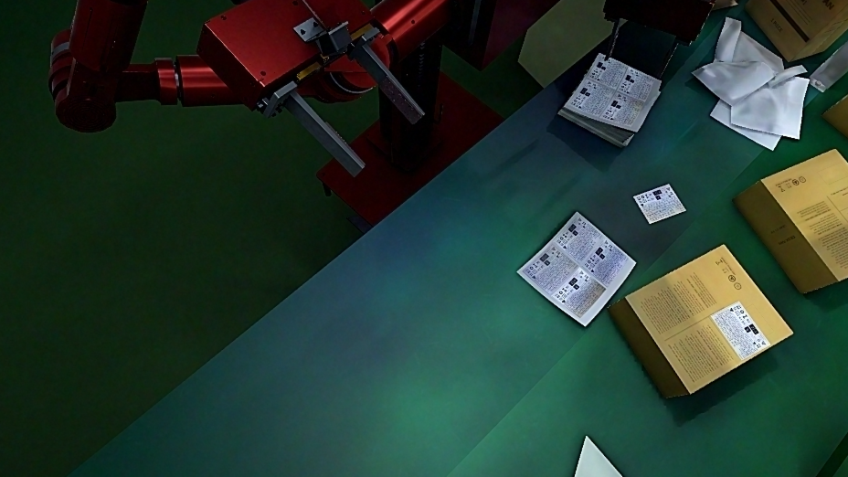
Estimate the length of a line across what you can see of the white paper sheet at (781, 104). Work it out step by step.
Physical size: about 11.8 cm
Edges: (744, 98), (802, 108)
Size in pixels = sqrt((802 - 744)^2 + (108 - 98)^2) = 59 px
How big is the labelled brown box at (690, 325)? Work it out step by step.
Physical size: about 22.7 cm
Edges: (637, 357), (757, 286)
Size in pixels = sqrt((757 - 637)^2 + (357 - 286)^2) = 139 px
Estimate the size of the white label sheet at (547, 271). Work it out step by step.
Physical size: about 8.1 cm
Edges: (535, 283), (565, 254)
Size in pixels = sqrt((565 - 535)^2 + (283 - 254)^2) = 42 px
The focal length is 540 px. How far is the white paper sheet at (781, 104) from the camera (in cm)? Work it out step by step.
Depth = focal length * physical size / size in pixels = 540 * 11.8 / 59 = 108.0 cm
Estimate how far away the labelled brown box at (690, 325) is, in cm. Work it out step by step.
Depth = focal length * physical size / size in pixels = 540 * 22.7 / 139 = 88.2 cm
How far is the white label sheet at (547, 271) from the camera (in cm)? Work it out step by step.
Depth = focal length * physical size / size in pixels = 540 * 8.1 / 42 = 104.1 cm
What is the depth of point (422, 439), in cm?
88.0
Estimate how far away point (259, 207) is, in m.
1.88
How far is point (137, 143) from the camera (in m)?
1.98
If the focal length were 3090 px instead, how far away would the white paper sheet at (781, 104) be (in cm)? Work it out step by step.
Depth = focal length * physical size / size in pixels = 3090 * 11.8 / 59 = 618.0 cm
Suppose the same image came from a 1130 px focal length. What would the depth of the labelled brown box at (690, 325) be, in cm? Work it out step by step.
Depth = focal length * physical size / size in pixels = 1130 * 22.7 / 139 = 184.5 cm
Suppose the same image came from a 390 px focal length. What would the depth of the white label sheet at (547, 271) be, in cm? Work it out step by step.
Depth = focal length * physical size / size in pixels = 390 * 8.1 / 42 = 75.2 cm
